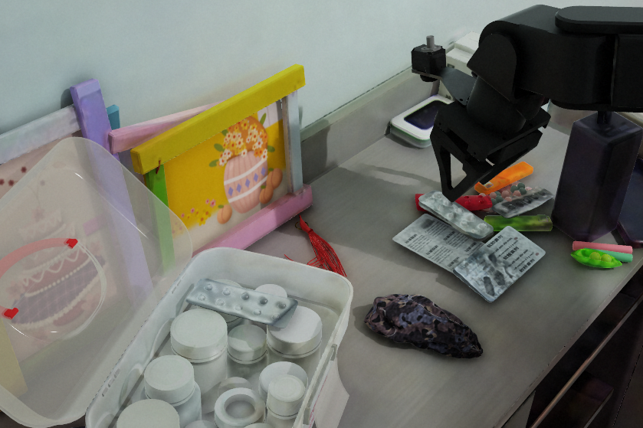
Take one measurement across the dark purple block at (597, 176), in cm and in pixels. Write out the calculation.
Real span ≈ 7.3 cm
Opposite edges: (562, 166), (628, 186)
Span in the image = √((628 − 562)² + (186 − 166)²) = 69 px
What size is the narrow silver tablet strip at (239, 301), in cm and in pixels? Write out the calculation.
Real span ≈ 8.4 cm
Opposite edges: (192, 290), (292, 315)
Span in the image = √((292 − 192)² + (315 − 290)²) = 103 px
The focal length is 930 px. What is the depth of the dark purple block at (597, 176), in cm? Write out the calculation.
Distance = focal length × real span ÷ span in the image = 930 × 7.3 ÷ 69 = 98.4 cm
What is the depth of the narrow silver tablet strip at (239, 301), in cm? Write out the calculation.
Distance = focal length × real span ÷ span in the image = 930 × 8.4 ÷ 103 = 75.8 cm
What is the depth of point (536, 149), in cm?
111.3
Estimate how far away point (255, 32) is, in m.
0.891
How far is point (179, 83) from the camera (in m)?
0.836
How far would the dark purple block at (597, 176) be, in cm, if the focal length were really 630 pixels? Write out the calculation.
Distance = focal length × real span ÷ span in the image = 630 × 7.3 ÷ 69 = 66.7 cm
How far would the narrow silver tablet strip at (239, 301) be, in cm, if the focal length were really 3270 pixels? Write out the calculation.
Distance = focal length × real span ÷ span in the image = 3270 × 8.4 ÷ 103 = 266.7 cm
